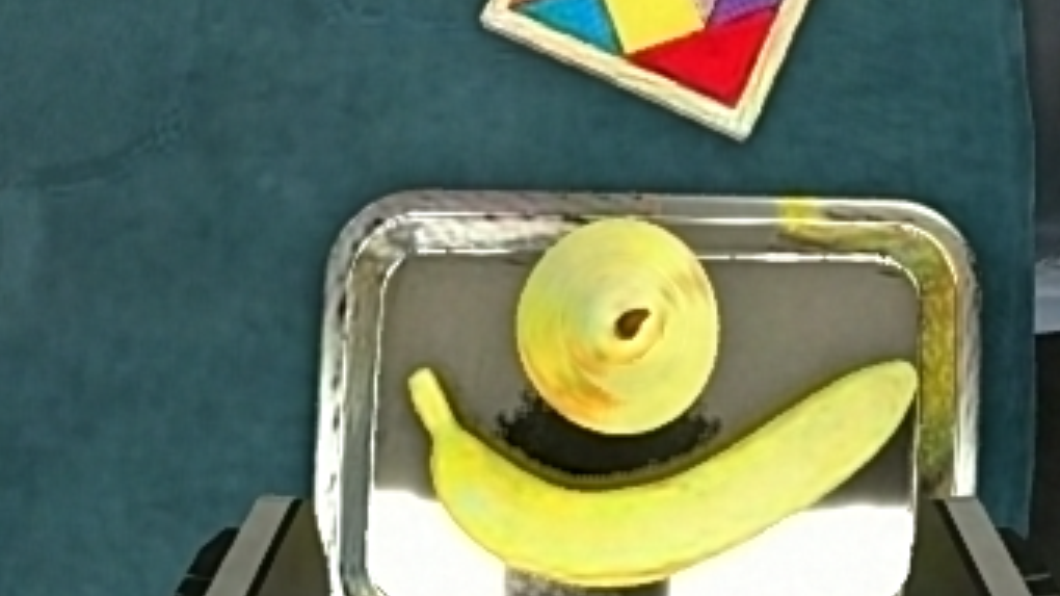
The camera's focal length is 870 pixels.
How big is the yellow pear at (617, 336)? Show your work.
Actual span ≈ 7.2 cm
Endpoints: (617, 219), (617, 432)
Apparent span = 432 − 219 = 213 px
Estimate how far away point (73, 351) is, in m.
0.330
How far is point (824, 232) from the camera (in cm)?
33.3
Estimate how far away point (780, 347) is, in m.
0.335
